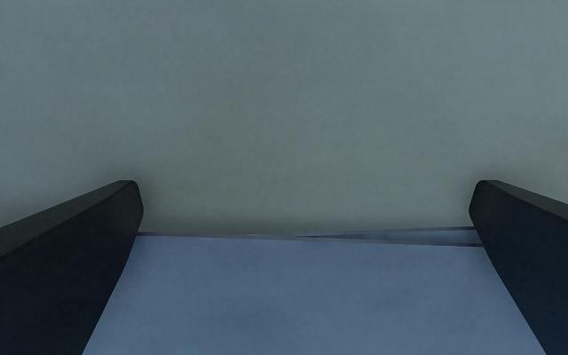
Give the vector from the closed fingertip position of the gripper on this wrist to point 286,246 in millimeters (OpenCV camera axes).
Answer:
(-5, 13, 1)

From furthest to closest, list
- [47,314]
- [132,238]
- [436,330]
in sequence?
[436,330] → [132,238] → [47,314]

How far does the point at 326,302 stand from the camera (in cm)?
9.5

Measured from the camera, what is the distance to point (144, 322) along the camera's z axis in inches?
3.82

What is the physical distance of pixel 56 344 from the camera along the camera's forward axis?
0.057 metres

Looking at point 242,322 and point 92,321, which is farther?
point 242,322

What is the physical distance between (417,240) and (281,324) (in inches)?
1.86

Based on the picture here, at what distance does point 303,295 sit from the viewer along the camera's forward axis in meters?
0.094

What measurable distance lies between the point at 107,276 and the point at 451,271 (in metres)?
0.087

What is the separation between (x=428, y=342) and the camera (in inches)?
4.03

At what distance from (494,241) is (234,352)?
0.081 metres

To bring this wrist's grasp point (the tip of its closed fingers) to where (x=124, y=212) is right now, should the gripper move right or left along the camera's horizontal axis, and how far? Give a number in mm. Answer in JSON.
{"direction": "left", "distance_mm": 43}

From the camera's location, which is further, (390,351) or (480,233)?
(390,351)

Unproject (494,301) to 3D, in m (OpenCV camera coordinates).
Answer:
(0.062, 0.036, 0.095)

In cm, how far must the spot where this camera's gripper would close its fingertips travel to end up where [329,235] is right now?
1.2

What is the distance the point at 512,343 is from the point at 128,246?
4.63 inches

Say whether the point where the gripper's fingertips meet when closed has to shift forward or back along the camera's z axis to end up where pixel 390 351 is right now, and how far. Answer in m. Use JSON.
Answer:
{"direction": "forward", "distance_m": 0.019}

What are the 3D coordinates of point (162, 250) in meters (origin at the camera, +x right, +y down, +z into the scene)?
(-0.032, 0.020, 0.087)

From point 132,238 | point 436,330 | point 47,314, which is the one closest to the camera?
point 47,314

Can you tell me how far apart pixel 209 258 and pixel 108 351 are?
4.9 centimetres

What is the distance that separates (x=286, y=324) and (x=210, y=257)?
32 millimetres

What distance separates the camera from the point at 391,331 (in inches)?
3.95

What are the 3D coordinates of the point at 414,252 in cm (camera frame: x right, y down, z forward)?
(3.5, 2.0, 8.8)

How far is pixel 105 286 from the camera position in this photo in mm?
69

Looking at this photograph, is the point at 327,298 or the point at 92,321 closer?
the point at 92,321

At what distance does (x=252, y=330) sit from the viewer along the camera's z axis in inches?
3.91

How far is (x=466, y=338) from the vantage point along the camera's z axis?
10.2 cm
